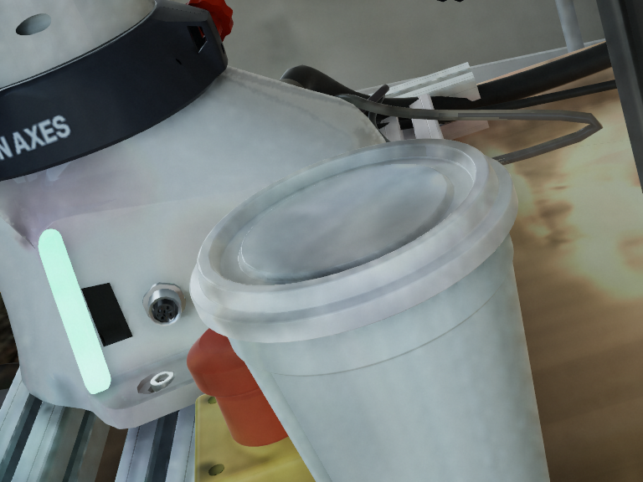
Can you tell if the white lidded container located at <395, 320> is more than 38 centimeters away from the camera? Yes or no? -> No
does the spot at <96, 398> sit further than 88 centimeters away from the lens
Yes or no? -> No
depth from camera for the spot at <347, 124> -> 50.8 centimeters
